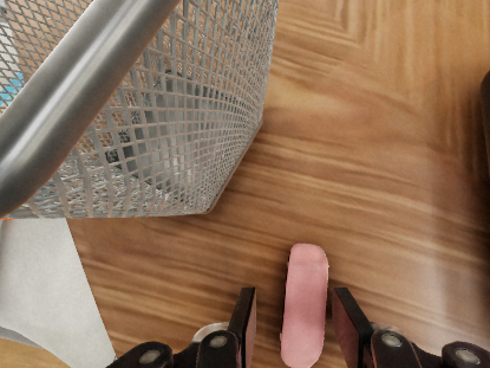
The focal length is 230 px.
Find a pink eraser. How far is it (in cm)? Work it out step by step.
Pixel: (309, 303)
Opposite edges: (283, 304), (325, 308)
Apparent span = √((325 - 283)² + (308 - 304)²) = 42 px
Actual span ≈ 2.1 cm
Distance = focal length × actual span / apparent span = 230 × 2.1 / 42 = 11.5 cm
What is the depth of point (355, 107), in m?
0.14
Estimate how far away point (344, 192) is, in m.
0.13
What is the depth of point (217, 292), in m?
0.12
